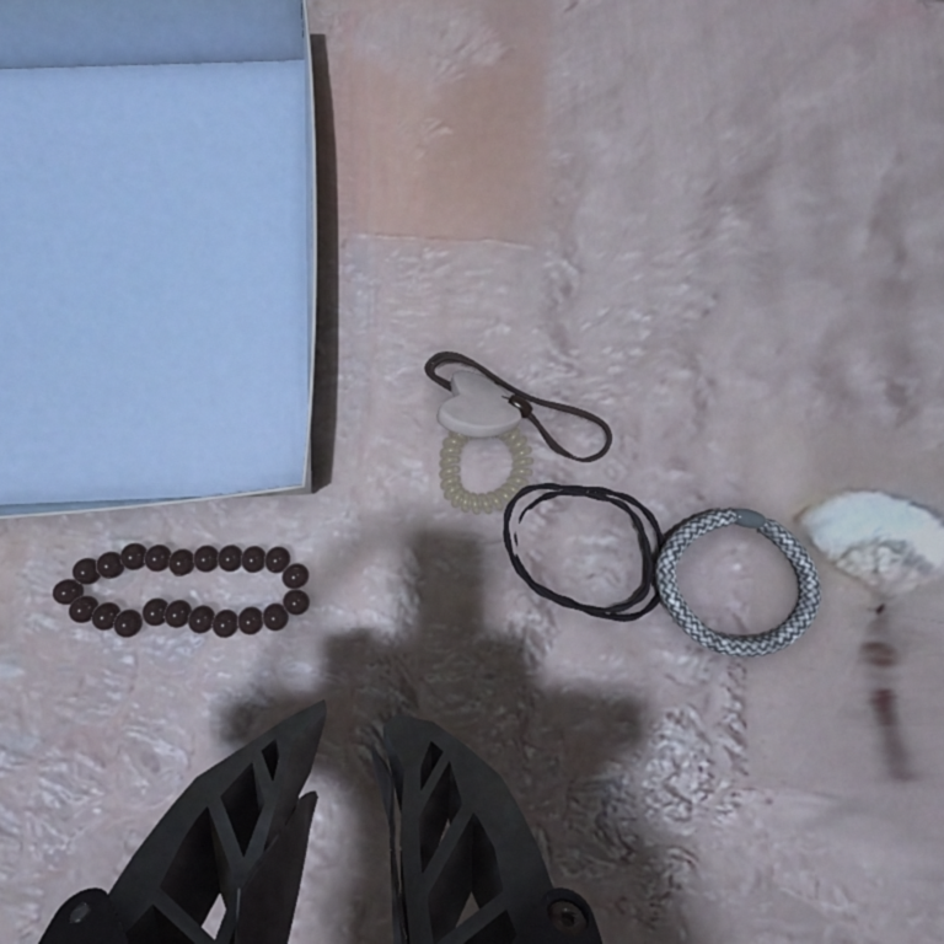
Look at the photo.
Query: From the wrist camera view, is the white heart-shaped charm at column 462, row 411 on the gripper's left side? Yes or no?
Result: No
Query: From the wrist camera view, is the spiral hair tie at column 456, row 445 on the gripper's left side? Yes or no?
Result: No
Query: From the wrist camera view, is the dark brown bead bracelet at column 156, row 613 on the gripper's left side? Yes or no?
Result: Yes
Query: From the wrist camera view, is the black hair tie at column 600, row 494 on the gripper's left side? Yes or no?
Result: No
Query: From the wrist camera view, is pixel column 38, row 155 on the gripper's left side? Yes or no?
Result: Yes
